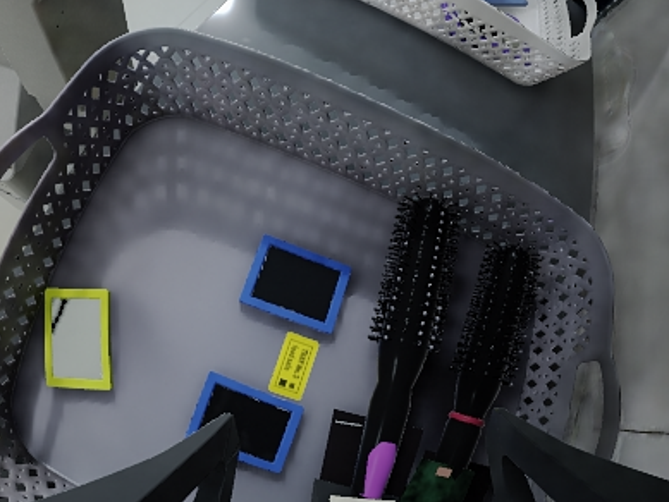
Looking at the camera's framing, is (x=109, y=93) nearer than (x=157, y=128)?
Yes

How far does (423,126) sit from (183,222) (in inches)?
5.64

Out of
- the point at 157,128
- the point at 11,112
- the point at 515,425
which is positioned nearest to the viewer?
the point at 515,425

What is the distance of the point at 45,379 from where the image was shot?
16.7 cm

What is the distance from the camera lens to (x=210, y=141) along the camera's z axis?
22.6 cm

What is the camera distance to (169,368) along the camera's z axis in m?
0.189

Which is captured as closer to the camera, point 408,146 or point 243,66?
point 243,66

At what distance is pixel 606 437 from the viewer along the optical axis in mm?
163

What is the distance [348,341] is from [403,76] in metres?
0.208

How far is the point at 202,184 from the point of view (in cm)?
21.8

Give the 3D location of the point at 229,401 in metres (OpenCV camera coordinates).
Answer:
(-0.056, 0.079, 0.189)

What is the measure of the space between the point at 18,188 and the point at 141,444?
0.809m

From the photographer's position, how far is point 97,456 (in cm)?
16.5

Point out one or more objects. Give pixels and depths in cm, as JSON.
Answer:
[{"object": "small blue mirror", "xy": [312, 293], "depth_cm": 21.4}, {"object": "black brush", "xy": [437, 483], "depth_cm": 18.0}]

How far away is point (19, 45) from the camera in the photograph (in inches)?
15.66

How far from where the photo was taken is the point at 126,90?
18.5 centimetres

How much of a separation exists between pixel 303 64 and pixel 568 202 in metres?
0.255

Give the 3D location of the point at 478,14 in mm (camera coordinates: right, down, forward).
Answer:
(114, -189, 253)
